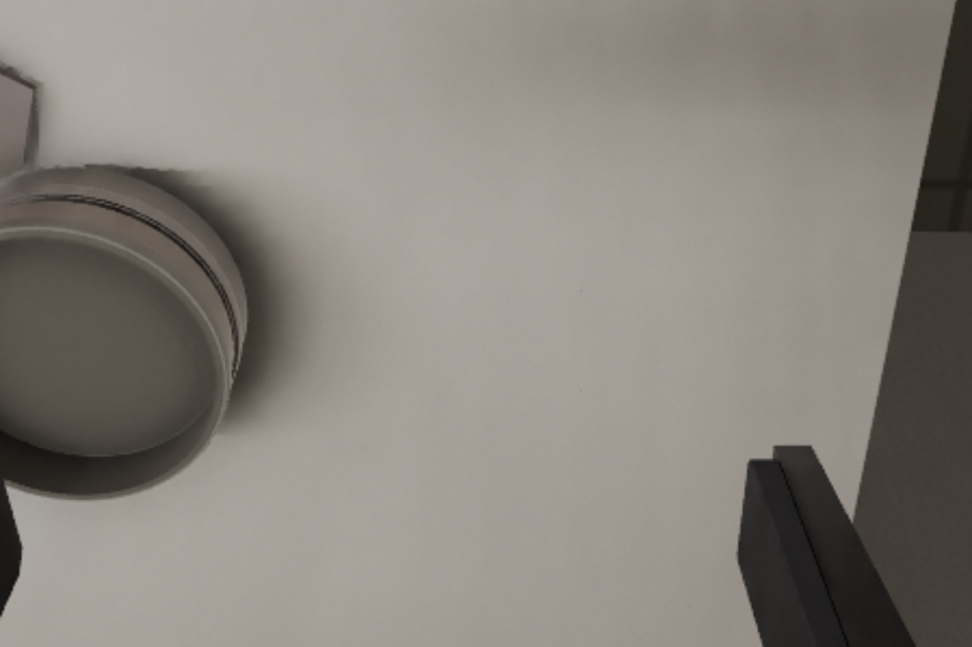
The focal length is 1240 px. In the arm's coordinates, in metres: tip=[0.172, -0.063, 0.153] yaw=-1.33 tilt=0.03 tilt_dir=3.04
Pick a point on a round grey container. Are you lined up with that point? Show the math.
Round grey container: pixel (85, 310)
Spot straight below the gripper: (420, 70)
Offset right in the picture ≈ -0.070 m
Offset up in the picture ≈ -0.048 m
Picture right, in the arm's axes = (cos(yaw), sin(yaw)) = (cos(-1.33), sin(-1.33)) = (0.238, -0.971)
Picture up, in the arm's axes = (-sin(yaw), cos(yaw)) = (0.971, 0.238)
Move = offset right × picture right + offset up × picture up = -0.070 × (0.238, -0.971) + (-0.048) × (0.971, 0.238) = (-0.063, 0.057) m
Target = tip + move = (0.172, -0.063) + (-0.063, 0.057) = (0.109, -0.006) m
Length of the move = √((-0.063)² + 0.057²) = 0.085 m
Lined up (within 0.02 m)? 0.085 ≥ 0.02, so no
